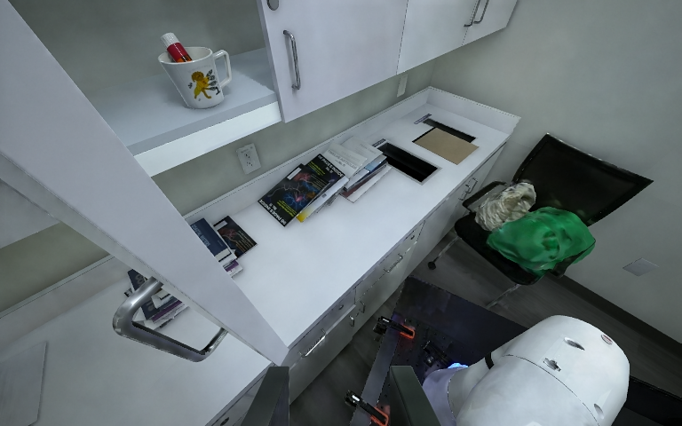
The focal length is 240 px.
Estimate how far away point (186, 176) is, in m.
0.817
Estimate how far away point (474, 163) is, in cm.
124.3
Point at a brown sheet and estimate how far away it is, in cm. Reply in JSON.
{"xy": [433, 143], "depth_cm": 135.8}
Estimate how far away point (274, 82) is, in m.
0.527
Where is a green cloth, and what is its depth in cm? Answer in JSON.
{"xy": [543, 230], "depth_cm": 108.3}
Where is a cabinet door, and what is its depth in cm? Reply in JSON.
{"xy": [441, 212], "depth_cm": 122.7}
